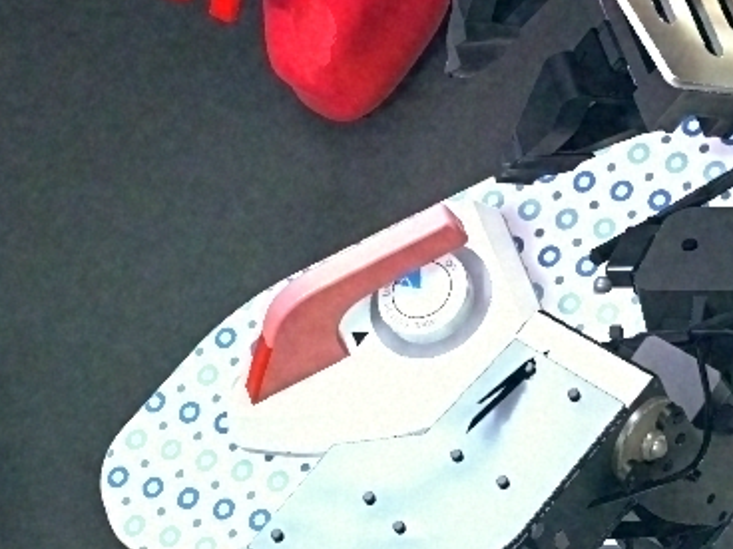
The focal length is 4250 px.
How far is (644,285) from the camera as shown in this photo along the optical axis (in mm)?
1295

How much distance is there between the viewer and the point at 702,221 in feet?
4.326

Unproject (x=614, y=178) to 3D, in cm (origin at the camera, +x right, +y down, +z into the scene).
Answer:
(9.2, -3.6, 157.6)

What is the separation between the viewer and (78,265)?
5.551 feet

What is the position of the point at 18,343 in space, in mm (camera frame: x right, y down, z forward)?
(-138, 27, 1686)

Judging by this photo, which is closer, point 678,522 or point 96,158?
point 678,522

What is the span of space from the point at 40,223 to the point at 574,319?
26.0 centimetres

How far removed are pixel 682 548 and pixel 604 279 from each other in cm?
11.7

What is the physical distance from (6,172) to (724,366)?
0.514 m

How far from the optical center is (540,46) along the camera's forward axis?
1.658 meters

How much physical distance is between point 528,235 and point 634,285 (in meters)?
0.272

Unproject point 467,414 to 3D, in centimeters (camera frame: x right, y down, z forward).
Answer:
(2.8, 3.9, 117.6)

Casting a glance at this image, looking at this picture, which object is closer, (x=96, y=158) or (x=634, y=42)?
(x=634, y=42)

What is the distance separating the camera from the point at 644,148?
1.577 meters

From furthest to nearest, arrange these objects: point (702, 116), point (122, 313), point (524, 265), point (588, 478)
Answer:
point (122, 313) → point (524, 265) → point (702, 116) → point (588, 478)

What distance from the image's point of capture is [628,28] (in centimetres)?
139.7

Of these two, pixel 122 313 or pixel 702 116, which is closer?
pixel 702 116

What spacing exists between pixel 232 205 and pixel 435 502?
0.527 m

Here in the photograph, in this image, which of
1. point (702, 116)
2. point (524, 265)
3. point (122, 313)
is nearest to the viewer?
point (702, 116)

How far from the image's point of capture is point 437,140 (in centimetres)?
165.6

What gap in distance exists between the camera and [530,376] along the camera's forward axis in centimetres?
117.6

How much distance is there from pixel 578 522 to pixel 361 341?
15.33 inches

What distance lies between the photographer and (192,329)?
165.8 centimetres
